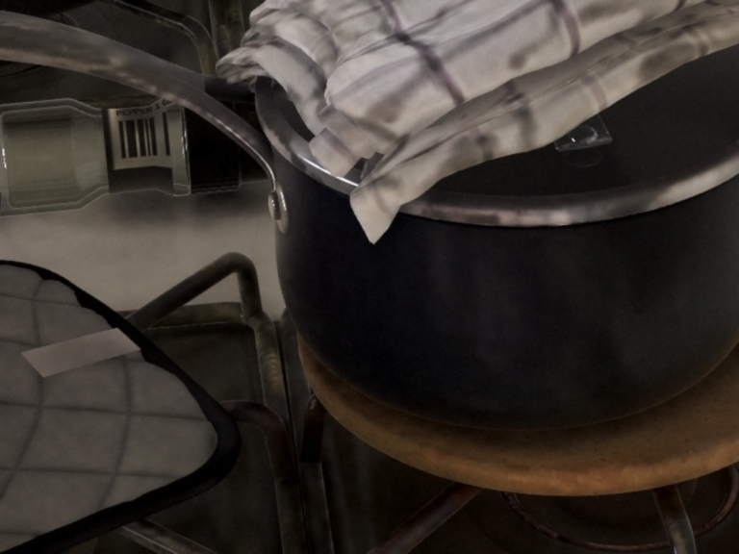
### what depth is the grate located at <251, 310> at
About 0.831 metres

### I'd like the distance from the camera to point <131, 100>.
About 0.984 metres

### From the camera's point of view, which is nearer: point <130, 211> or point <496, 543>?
Point <496, 543>

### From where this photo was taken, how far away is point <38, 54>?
About 0.703 metres

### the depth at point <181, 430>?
About 0.703 metres

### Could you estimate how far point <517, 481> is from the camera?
About 0.680 metres

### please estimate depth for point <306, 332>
About 0.711 metres

